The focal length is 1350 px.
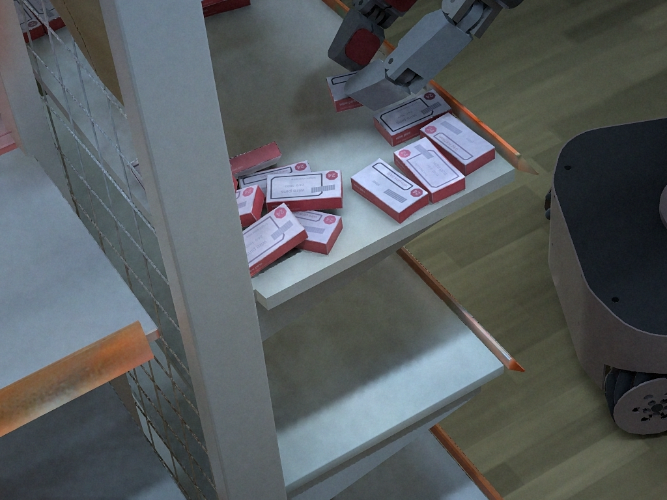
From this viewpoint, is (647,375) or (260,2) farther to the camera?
(647,375)

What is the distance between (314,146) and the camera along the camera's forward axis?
4.201ft

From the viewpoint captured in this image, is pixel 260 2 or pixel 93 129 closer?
pixel 93 129

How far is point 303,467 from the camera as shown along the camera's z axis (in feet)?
4.527

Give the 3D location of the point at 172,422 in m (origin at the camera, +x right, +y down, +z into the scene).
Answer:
(-0.214, 0.230, 1.802)

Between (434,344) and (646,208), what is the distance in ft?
2.744

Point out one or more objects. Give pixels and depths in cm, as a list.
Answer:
- wire grid (49, 30): 125.1 cm

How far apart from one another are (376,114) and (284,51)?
143 millimetres

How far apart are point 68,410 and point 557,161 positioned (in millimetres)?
1088

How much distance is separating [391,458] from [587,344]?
0.556 meters

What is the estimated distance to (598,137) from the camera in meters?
2.325

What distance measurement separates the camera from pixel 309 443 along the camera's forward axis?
4.593 ft

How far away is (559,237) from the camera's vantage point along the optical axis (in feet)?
7.374

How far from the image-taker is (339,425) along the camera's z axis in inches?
55.64

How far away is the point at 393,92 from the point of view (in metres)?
1.200

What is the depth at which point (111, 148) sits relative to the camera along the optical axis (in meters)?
1.310

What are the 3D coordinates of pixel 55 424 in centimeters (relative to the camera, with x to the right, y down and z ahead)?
(-30.7, 19.2, 149.1)
